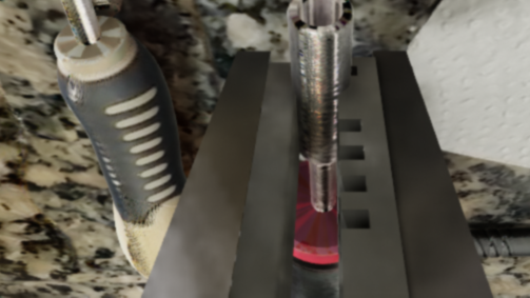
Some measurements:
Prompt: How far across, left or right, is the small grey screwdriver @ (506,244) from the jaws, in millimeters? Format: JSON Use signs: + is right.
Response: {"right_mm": 37}

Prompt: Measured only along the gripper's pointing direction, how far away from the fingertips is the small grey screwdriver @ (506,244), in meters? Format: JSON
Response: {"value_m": 0.039}

